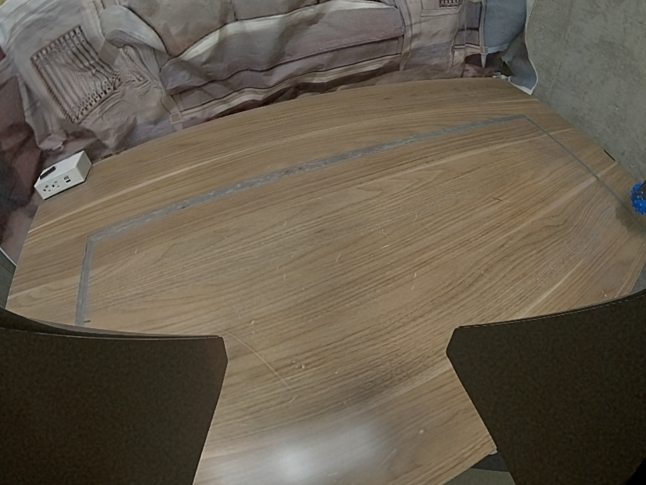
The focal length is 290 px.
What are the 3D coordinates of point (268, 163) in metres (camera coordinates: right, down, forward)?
(-0.091, -0.134, 0.469)

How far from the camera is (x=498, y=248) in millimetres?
353

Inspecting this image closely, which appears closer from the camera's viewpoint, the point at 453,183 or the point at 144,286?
the point at 144,286

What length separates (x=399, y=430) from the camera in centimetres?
22.9

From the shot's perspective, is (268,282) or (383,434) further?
(268,282)

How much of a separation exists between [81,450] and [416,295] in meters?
0.331

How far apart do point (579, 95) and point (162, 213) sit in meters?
1.137

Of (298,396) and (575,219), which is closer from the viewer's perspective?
(298,396)

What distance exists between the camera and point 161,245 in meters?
0.365

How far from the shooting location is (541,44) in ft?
1.943

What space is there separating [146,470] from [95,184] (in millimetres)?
642

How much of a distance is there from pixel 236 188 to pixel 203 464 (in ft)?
1.245

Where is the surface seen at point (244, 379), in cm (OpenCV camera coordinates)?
(-7.6, 14.0, 26.2)

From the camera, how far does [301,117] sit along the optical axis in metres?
0.567

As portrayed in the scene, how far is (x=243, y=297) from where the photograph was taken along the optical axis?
31.9cm

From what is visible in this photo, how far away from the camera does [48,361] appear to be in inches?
0.68

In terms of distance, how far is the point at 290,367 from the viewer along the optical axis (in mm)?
271
